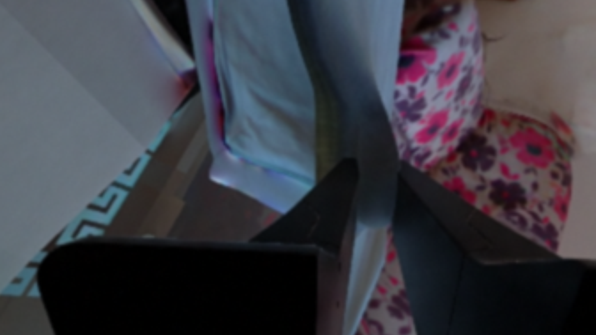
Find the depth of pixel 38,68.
21.6 cm
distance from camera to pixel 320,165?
11.7 cm
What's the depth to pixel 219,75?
25.9 cm
